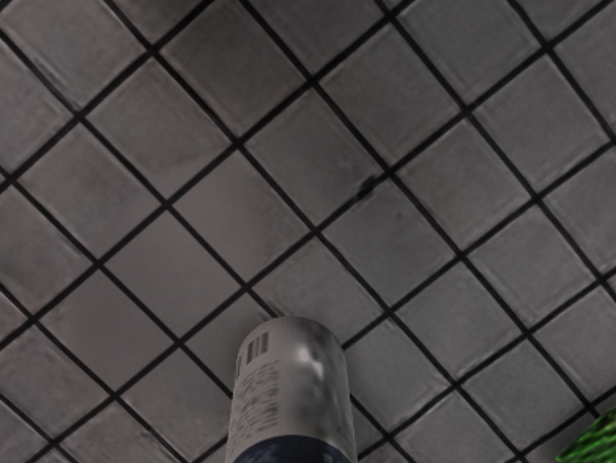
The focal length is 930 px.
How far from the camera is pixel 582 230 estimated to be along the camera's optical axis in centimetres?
37.8

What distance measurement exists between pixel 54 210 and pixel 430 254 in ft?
0.50

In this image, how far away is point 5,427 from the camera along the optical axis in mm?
406

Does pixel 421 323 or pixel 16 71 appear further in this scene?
pixel 421 323

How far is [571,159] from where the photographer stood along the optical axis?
0.37 metres

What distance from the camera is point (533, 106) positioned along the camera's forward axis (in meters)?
0.36

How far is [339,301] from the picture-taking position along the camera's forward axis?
38.8 cm

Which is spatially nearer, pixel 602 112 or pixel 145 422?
pixel 602 112

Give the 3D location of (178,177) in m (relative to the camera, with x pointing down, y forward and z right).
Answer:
(-0.021, 0.369, -0.051)

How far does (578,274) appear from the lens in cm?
38.5

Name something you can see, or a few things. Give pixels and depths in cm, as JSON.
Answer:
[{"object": "tall cylindrical bottle", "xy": [276, 435], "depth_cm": 30.1}]

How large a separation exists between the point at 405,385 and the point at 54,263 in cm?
15.6

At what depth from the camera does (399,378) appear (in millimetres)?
400

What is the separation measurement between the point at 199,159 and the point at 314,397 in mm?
106

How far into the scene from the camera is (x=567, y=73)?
0.35 meters

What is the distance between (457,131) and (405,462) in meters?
0.15

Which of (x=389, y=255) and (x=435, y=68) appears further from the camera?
(x=389, y=255)

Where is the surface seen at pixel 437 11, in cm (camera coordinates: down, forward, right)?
(-8.2, 34.8, 4.8)
